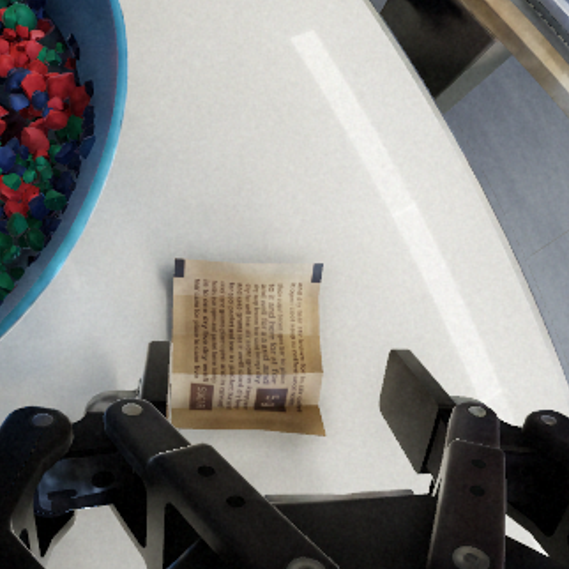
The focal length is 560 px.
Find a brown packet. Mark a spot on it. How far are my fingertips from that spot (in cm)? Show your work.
Where the fingertips would meet: at (276, 365), depth ~ 16.9 cm
Brown packet: at (227, 336), depth ~ 18.4 cm
Ahead = object depth - fingertip depth = 18.4 - 16.9 = 1.5 cm
Right of the fingertips ~ -1.5 cm
Down from the fingertips ~ -0.8 cm
Total distance = sqrt(ahead**2 + right**2 + down**2) = sqrt(1.5**2 + (-1.5)**2 + (-0.8)**2) = 2.3 cm
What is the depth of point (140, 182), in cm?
19.5
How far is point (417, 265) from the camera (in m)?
0.202
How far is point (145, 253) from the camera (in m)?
0.192
